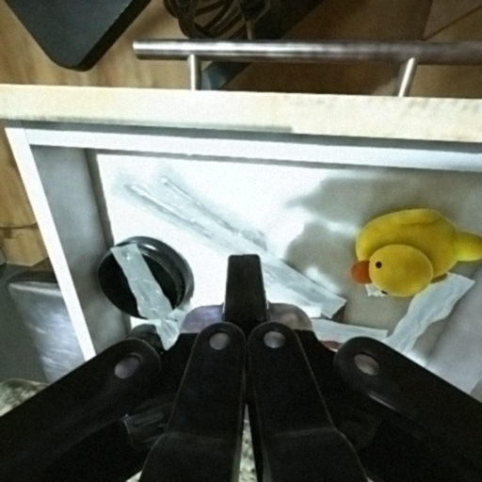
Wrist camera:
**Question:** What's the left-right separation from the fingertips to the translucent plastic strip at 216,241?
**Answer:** left: 0.026 m

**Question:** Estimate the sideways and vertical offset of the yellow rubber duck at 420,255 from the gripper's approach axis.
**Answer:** right: 0.122 m, then down: 0.027 m

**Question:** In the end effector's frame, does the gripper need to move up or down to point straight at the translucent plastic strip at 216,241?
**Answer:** down

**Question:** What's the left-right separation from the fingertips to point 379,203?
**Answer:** right: 0.120 m

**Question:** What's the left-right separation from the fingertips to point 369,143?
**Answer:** right: 0.077 m

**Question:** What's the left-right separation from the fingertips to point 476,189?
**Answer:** right: 0.191 m

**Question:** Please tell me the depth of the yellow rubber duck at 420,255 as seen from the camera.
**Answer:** 0.166 m

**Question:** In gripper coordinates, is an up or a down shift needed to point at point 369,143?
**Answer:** up

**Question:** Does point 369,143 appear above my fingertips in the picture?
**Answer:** yes

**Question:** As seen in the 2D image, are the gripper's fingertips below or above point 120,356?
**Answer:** above

